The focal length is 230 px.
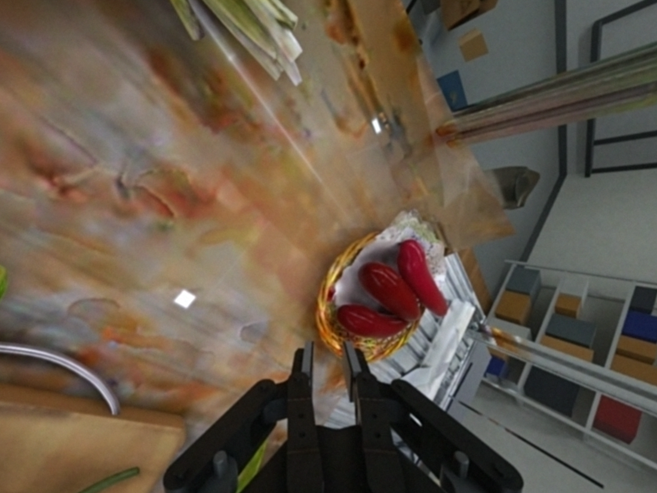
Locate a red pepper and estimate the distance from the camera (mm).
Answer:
[387, 296], 273 mm

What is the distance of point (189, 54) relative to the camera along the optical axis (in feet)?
0.572

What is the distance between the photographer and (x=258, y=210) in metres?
0.218

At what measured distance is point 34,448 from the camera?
0.409ft

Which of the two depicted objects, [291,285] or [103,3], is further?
[291,285]

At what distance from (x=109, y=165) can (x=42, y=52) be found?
0.062 metres

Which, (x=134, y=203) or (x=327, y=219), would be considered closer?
(x=134, y=203)

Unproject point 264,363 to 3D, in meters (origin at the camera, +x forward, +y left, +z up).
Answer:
(0.239, 0.073, -0.131)

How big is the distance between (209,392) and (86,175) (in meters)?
0.204

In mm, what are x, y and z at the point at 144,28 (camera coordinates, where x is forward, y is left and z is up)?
(157, 125, 144)

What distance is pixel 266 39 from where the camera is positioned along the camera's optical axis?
15.6 centimetres

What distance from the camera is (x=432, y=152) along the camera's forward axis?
11.40 inches

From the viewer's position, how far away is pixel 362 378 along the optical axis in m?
0.128

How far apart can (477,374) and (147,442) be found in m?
1.260

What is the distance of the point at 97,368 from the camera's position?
0.505ft

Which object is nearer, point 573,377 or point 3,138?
point 3,138

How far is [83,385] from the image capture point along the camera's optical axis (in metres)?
0.150

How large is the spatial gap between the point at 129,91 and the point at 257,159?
9.3 centimetres
